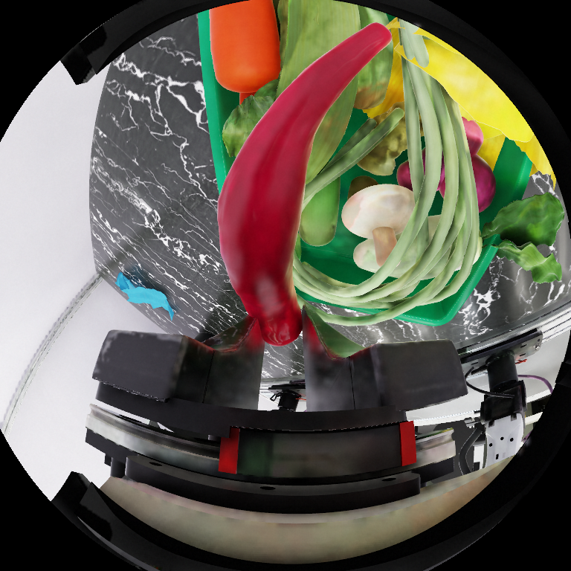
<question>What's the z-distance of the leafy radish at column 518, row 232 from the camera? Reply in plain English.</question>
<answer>The leafy radish at column 518, row 232 lies at roughly 9.5 cm from the camera.</answer>
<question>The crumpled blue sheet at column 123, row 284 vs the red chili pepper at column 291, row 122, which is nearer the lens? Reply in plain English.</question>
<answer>Looking at the crumpled blue sheet at column 123, row 284 and the red chili pepper at column 291, row 122, the camera sits closer to the red chili pepper.</answer>
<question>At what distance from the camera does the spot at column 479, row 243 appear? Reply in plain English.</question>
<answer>Seen from the camera, the spot at column 479, row 243 lies at a depth of 12.6 cm.</answer>
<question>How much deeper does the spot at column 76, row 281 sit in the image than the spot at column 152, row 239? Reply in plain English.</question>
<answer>From the viewpoint, the spot at column 76, row 281 is farther than the spot at column 152, row 239 by approximately 14.8 cm.</answer>
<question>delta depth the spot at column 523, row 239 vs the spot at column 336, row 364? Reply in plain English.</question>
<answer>The spot at column 523, row 239 is more remote from the camera than the spot at column 336, row 364 by 3.4 cm.</answer>
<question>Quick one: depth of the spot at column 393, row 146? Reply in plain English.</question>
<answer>In camera coordinates, the spot at column 393, row 146 has a depth of 12.1 cm.</answer>
